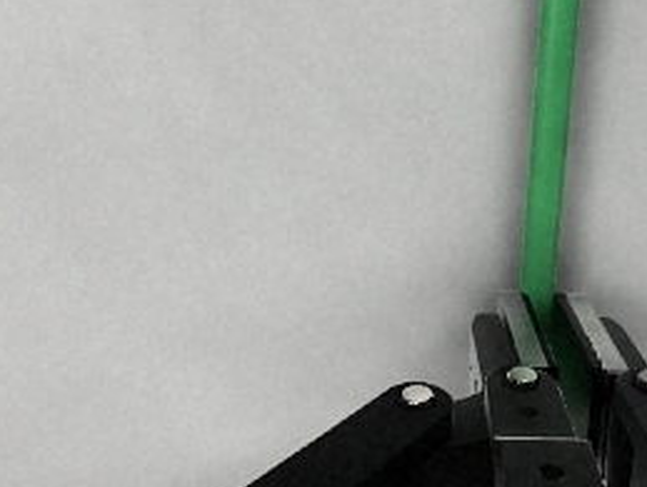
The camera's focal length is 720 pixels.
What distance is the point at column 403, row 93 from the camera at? Roughly 153 millimeters
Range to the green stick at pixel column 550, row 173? Roughly 146 millimeters
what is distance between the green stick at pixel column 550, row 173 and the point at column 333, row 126 Roughly 48 millimeters
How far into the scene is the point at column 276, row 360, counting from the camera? Roughly 178 millimeters
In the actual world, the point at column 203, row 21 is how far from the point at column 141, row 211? Roughly 45 millimeters
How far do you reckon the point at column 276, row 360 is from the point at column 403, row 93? Roughly 71 millimeters
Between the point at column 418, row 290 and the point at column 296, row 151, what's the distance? Roughly 43 millimeters
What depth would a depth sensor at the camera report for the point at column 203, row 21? Roughly 153 millimeters
